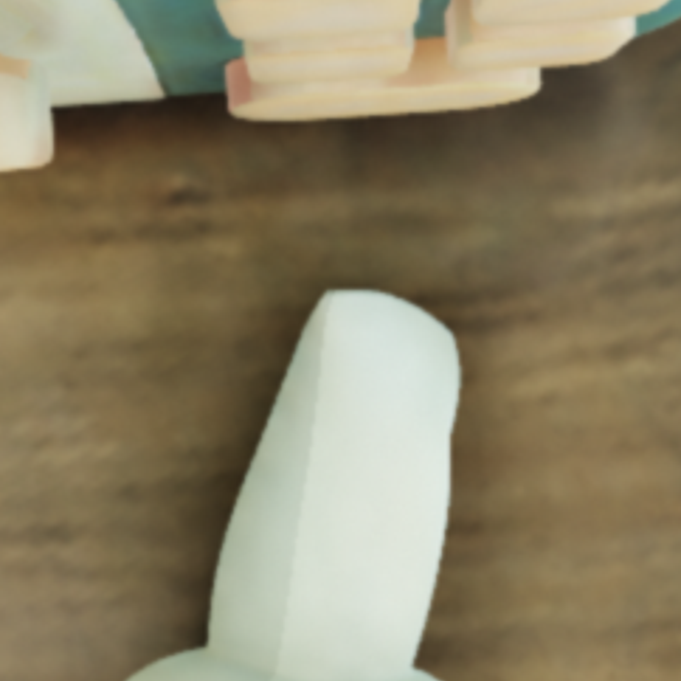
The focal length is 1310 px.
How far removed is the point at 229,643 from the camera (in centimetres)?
15.5

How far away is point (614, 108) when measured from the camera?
179mm

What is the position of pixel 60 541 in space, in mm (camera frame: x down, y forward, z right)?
(27, 178, -38)

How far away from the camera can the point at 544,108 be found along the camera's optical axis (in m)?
0.179

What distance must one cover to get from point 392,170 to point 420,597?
59 mm

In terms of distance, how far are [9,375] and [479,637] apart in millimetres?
73

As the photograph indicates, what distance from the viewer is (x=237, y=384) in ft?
0.585

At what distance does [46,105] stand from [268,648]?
0.067 m

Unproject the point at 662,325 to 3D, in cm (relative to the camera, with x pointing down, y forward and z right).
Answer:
(-0.2, 17.9, 4.4)

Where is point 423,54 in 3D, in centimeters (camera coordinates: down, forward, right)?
(-3.2, 14.7, 0.9)

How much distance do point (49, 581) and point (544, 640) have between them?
0.223 feet

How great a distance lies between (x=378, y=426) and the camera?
15.3cm

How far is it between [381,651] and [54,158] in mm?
79

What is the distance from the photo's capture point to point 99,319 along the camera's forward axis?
0.178 metres

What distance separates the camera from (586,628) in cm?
18.0

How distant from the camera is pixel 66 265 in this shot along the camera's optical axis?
0.178 meters

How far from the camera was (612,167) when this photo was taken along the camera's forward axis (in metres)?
0.179
